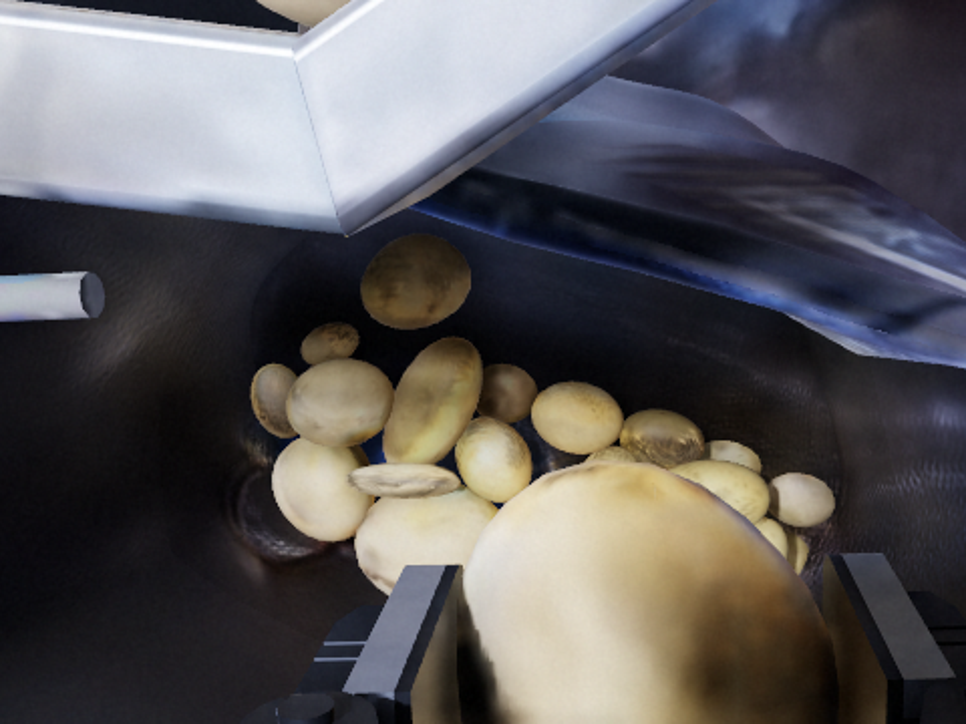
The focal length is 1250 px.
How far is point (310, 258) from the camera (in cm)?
56.1
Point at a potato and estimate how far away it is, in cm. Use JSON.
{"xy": [484, 465], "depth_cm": 54.7}
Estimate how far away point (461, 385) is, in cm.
53.8
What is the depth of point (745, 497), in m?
0.533
